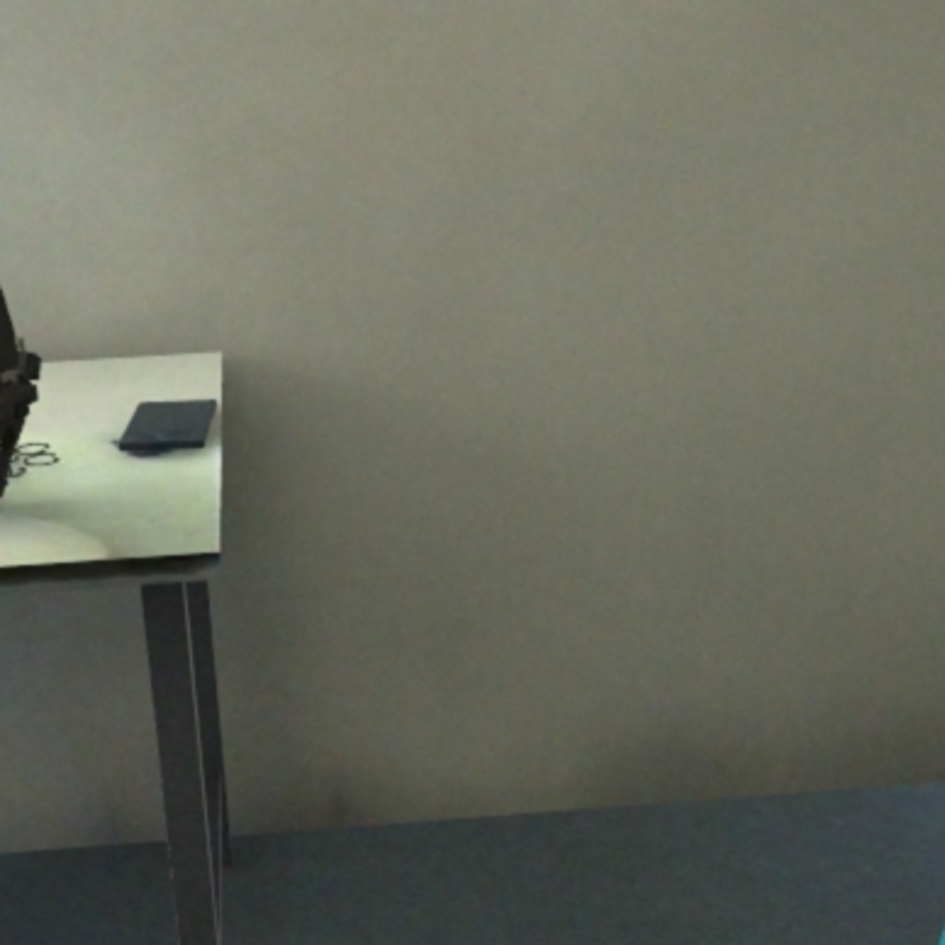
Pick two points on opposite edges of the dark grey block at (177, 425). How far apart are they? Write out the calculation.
True size ≈ 9.1 cm
Opposite edges: (127, 425), (211, 425)
Size in pixels = 211 - 127 = 84 px
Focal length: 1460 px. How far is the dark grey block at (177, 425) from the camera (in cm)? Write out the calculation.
Distance from the camera = focal length · true size / size in pixels = 1460 · 9.1 / 84 = 158.2 cm
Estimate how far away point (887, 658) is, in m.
2.115
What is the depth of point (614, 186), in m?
1.824
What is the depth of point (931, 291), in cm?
190.4
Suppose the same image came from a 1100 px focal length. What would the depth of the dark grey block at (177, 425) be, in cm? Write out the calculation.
Distance from the camera = focal length · true size / size in pixels = 1100 · 9.1 / 84 = 119.2 cm
